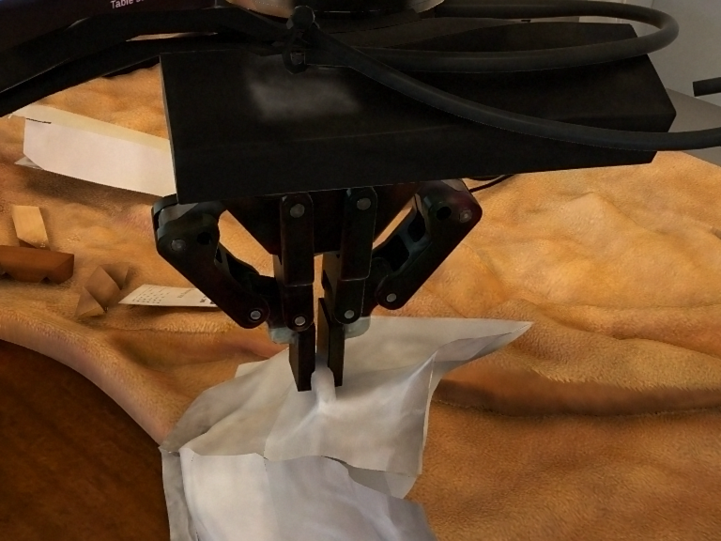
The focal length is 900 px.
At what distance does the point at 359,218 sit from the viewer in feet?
1.122

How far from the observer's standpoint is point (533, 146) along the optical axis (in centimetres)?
24.1

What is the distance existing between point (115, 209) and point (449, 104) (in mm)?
593

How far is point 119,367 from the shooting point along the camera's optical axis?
1.958ft

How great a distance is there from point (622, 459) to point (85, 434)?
0.342 metres

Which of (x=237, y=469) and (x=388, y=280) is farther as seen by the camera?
(x=237, y=469)

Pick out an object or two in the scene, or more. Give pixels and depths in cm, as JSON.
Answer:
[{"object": "white sachet packet", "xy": [176, 297], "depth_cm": 65.0}, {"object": "long white paper package", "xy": [142, 165], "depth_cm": 74.3}]

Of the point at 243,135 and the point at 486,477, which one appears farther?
the point at 486,477

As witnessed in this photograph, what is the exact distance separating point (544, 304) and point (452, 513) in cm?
18.8

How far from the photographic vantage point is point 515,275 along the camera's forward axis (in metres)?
0.723

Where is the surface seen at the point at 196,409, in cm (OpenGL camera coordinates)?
(-9.1, -7.7, -50.4)

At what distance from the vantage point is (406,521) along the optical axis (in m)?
0.366

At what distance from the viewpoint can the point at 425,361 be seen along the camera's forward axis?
1.249ft

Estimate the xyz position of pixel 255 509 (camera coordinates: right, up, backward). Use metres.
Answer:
(-0.049, -0.112, -0.423)

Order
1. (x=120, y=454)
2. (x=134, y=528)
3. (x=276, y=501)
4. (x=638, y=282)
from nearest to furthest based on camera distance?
(x=276, y=501) < (x=134, y=528) < (x=120, y=454) < (x=638, y=282)

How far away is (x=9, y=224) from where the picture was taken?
75.1cm

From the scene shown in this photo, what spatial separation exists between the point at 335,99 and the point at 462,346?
19.0 centimetres

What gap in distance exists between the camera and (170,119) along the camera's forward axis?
219mm
